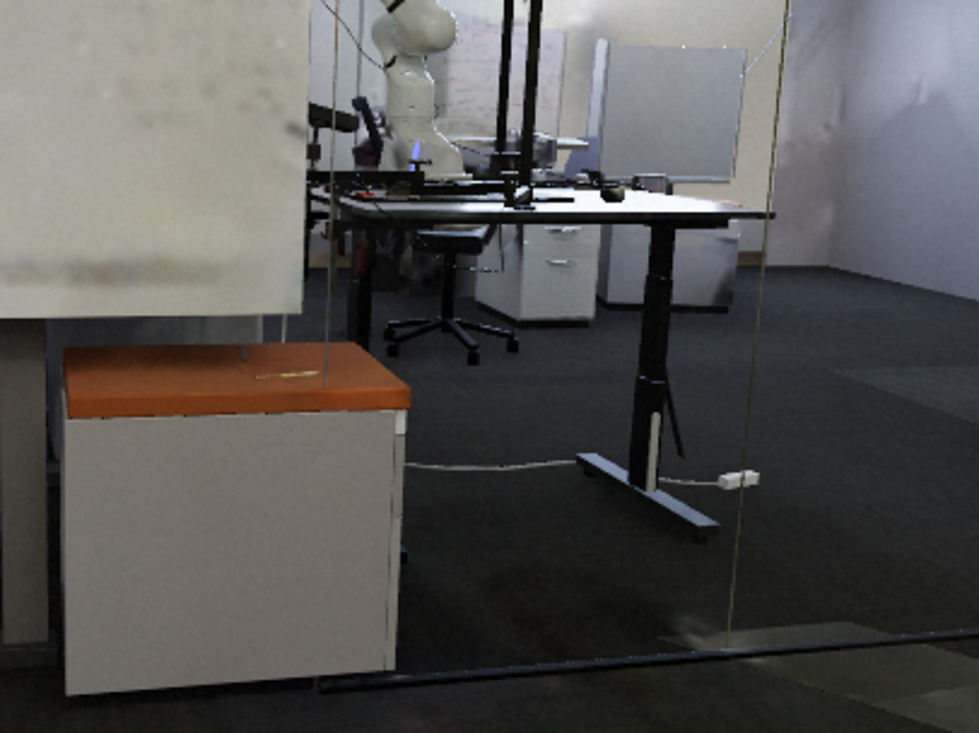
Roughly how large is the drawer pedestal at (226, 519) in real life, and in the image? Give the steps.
True size ≈ 58.0 cm
Endpoints: (60, 519), (399, 519)
Size in the image = 399 − 60 = 339 px
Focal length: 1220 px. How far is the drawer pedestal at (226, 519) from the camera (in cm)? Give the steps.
Distance = focal length × true size / size in the image = 1220 × 58.0 / 339 = 208.7 cm
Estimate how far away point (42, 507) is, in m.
2.183
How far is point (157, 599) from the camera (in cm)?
206.7
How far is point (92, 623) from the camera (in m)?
2.049
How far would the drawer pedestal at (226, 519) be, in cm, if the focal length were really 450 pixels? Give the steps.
Distance = focal length × true size / size in the image = 450 × 58.0 / 339 = 77.0 cm
